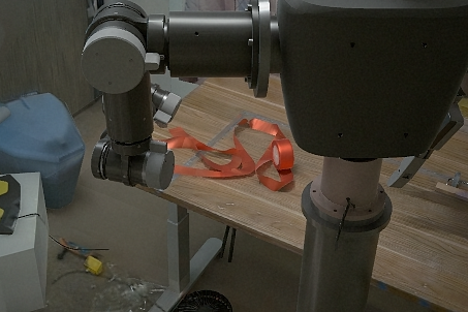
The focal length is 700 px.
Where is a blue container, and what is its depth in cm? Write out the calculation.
Pixel: (10, 144)
Opposite edges: (6, 100), (73, 196)
Apparent size = sqrt((73 - 6)^2 + (196 - 100)^2) = 117 px
Real size: about 51.6 cm
Distance = focal length * real size / apparent size = 700 * 51.6 / 117 = 308.7 cm
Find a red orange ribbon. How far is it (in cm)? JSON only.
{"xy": [285, 156], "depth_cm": 194.2}
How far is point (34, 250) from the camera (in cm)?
252.3
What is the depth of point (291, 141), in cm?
211.9
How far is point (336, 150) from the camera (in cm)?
110.4
